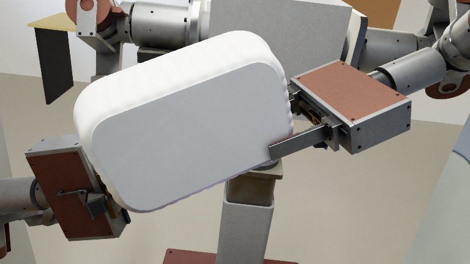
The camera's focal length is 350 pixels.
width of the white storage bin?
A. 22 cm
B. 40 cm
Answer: A. 22 cm
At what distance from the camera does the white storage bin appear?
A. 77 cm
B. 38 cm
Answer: B. 38 cm
